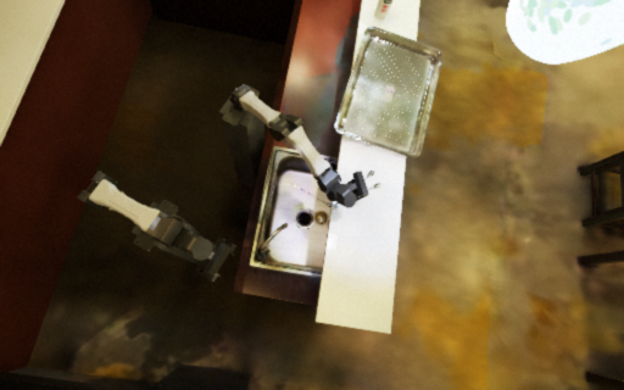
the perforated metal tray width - 0.39 m
